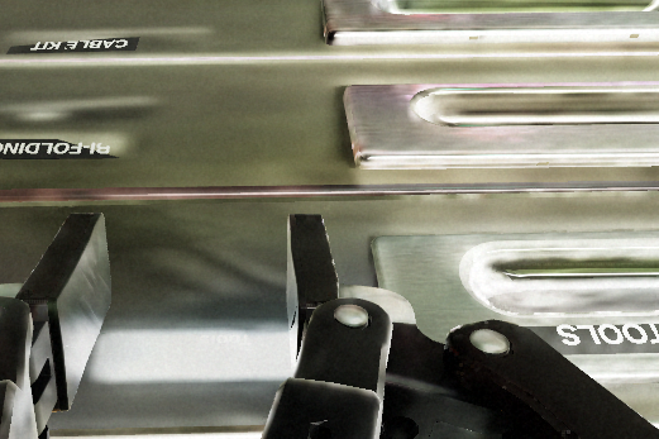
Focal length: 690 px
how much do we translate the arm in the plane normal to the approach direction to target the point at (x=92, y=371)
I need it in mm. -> 29 millimetres left; 43 millimetres down
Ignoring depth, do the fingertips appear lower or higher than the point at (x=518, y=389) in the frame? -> higher
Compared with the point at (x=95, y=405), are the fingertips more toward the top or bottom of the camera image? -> top
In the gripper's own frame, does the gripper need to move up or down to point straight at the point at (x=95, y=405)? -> down
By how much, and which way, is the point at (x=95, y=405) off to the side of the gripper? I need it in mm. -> 27 millimetres left
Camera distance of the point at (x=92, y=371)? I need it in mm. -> 179 millimetres
